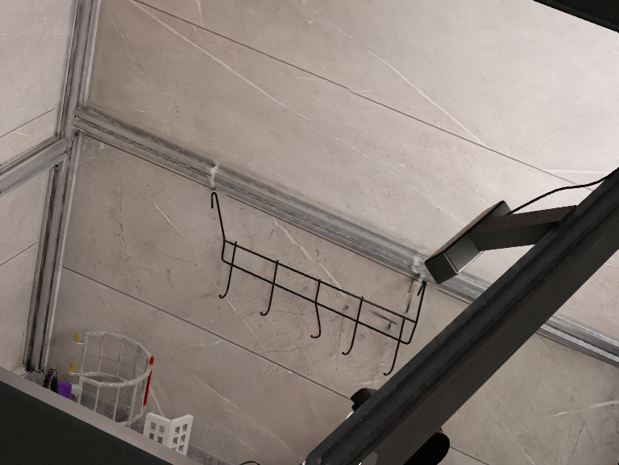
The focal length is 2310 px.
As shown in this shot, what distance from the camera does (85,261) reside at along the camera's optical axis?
149.55 inches

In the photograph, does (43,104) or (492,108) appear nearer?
(492,108)

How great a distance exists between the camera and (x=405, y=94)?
337.7 centimetres

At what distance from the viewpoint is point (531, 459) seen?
11.528 feet

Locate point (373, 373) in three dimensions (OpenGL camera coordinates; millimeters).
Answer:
(100, -219, -3600)

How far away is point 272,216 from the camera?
3.582m

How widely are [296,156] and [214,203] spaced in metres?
0.184

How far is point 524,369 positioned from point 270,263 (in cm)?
44.4

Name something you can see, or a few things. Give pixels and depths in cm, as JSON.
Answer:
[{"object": "black rack", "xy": [422, 295], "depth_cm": 347.2}, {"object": "white perforated panel", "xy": [169, 430], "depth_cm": 362.8}]

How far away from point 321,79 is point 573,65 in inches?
16.23

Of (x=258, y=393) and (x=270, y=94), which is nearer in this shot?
(x=270, y=94)

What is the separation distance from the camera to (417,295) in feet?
11.321

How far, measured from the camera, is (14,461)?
2.228 meters

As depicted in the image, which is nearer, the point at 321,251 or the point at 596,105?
the point at 596,105

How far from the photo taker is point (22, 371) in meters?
3.884

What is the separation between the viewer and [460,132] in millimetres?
3355

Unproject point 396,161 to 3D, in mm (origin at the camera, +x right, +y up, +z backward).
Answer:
(130, 104, -3429)

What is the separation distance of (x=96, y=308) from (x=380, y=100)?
27.61 inches
